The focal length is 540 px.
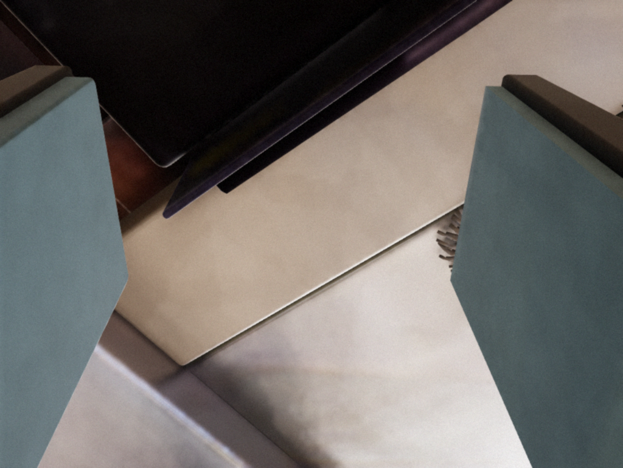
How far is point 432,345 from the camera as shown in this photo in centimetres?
17.5

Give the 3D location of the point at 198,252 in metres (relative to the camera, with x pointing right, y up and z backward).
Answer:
(-0.033, -0.005, -0.157)

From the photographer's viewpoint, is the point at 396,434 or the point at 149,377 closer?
the point at 149,377

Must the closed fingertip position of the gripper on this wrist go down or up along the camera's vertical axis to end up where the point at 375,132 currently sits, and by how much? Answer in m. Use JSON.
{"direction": "up", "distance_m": 0.020}

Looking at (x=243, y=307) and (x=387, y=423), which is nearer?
(x=243, y=307)

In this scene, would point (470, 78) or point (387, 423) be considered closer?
point (470, 78)

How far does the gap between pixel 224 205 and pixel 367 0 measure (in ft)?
0.210

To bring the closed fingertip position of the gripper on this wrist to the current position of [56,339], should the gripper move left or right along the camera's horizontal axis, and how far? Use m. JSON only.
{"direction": "left", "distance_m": 0.022}

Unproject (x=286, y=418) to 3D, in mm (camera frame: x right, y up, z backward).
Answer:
(-9, -67, -196)

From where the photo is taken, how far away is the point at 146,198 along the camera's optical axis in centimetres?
16.8

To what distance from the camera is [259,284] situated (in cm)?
16.2

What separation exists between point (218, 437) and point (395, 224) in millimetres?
94

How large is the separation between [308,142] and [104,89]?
0.052m

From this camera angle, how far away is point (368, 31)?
0.123 m

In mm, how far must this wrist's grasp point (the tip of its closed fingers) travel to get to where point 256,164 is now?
72

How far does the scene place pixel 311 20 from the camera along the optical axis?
0.402 feet

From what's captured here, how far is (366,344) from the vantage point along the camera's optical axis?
0.176 meters

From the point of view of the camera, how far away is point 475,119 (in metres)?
0.134

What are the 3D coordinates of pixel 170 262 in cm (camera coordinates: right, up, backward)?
(-4.2, -0.8, -15.9)

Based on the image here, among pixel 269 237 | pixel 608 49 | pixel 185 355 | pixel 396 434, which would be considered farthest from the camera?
pixel 396 434

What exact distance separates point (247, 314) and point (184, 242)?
0.103ft

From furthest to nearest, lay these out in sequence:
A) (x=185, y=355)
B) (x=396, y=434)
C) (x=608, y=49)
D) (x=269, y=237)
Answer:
(x=396, y=434) → (x=185, y=355) → (x=269, y=237) → (x=608, y=49)

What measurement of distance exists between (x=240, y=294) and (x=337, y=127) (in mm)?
61

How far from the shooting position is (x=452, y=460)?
0.675ft

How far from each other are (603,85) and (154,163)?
12.3 cm

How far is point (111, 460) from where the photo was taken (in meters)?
0.180

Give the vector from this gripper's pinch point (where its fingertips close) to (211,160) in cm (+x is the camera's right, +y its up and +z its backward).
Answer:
(-2.1, 1.2, -5.8)
